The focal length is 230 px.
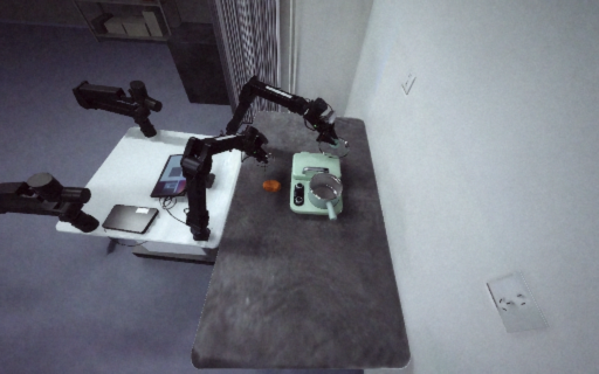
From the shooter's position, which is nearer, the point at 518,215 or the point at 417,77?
the point at 518,215

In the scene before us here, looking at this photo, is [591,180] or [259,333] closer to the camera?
[591,180]

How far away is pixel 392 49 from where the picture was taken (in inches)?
47.12

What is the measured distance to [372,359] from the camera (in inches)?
31.82

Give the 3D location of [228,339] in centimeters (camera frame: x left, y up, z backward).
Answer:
(25.6, -55.1, -82.0)

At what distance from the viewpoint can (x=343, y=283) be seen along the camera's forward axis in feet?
3.13

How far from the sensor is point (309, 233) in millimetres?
1077

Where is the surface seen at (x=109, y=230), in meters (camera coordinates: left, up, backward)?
(0.845, -0.195, -1.009)

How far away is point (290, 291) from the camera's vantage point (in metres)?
0.92

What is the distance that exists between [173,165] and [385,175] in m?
1.12

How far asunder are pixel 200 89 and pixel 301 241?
2419mm

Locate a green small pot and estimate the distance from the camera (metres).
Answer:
(325,196), 1.135 metres

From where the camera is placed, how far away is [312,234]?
1.07 metres

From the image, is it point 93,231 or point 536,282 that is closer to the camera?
point 536,282

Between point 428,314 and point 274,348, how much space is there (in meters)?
0.54

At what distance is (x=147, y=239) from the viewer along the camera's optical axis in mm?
1005

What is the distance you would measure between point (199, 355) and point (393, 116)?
1.29 metres

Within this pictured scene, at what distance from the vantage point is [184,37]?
7.530 ft
